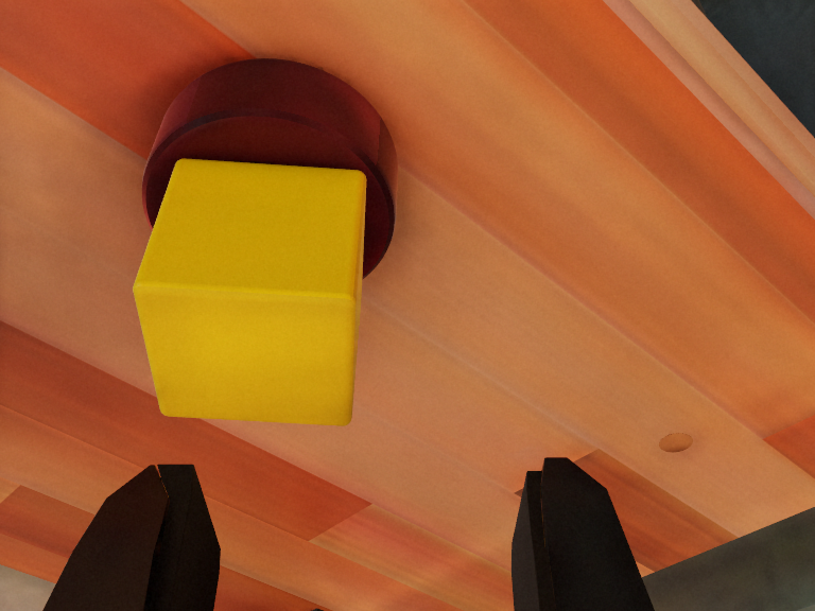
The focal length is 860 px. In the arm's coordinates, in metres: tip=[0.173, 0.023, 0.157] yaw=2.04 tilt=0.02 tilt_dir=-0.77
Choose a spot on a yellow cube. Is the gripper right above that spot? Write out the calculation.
Yellow cube: pixel (265, 272)
Where the gripper would land: (382, 235)
Gap right in the picture ≈ -0.014 m
Gap up in the picture ≈ 0.030 m, ignoring height (the point only appears below the landing spot because of the viewpoint)
Picture right, in the arm's axes = (cos(yaw), sin(yaw)) = (cos(2.04), sin(2.04)) = (-0.452, 0.892)
Picture up, in the arm's axes = (-sin(yaw), cos(yaw)) = (-0.892, -0.452)
Move = gap right · picture right + gap up · picture up = -0.014 · (-0.452, 0.892) + 0.030 · (-0.892, -0.452) = (-0.020, -0.026) m
Goal = tip + move = (0.173, 0.023) + (-0.020, -0.026) = (0.153, -0.003) m
Distance to move = √((-0.020)² + (-0.026)²) = 0.033 m
Lined up (within 0.02 m)? 0.033 ≥ 0.02, so no
